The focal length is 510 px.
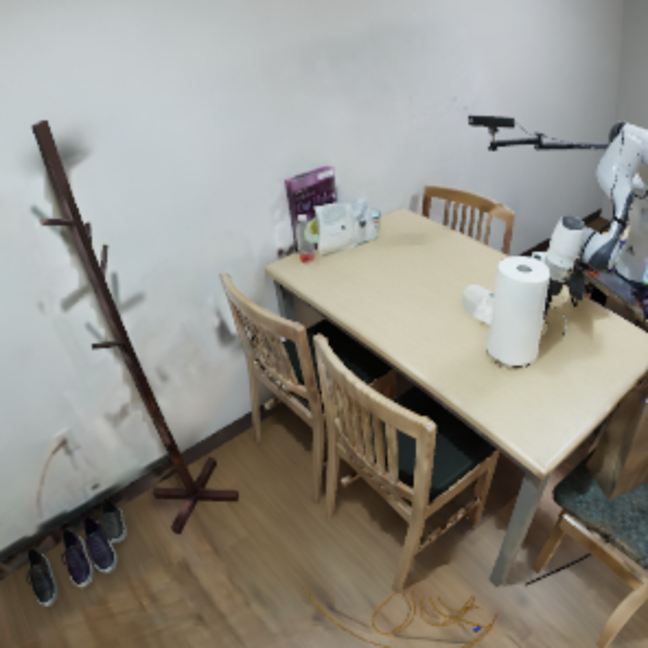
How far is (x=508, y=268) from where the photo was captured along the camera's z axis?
129.0 centimetres

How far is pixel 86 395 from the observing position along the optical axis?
1.703m

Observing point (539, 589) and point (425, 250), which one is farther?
point (425, 250)

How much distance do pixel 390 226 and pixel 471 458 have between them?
107.4cm

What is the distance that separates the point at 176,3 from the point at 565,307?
1.586m

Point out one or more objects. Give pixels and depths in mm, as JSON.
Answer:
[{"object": "white paper towel roll", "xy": [522, 316], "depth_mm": 1291}]

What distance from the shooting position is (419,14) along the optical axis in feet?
6.187

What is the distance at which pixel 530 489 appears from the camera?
1212 millimetres

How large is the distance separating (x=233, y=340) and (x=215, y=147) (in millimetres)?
787

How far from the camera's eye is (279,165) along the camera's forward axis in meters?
1.828

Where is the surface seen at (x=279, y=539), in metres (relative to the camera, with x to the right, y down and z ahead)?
(-0.170, 0.831, 1.839)

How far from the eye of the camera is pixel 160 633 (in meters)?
1.532

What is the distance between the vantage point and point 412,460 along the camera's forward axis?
152.8 centimetres

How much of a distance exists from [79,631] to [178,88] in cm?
197.4

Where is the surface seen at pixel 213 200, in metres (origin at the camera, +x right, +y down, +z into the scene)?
(-0.378, -0.439, 1.722)

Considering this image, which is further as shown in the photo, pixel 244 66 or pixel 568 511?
pixel 244 66

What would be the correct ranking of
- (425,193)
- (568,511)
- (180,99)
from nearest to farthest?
(568,511)
(180,99)
(425,193)

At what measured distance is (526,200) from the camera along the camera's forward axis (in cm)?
301.8
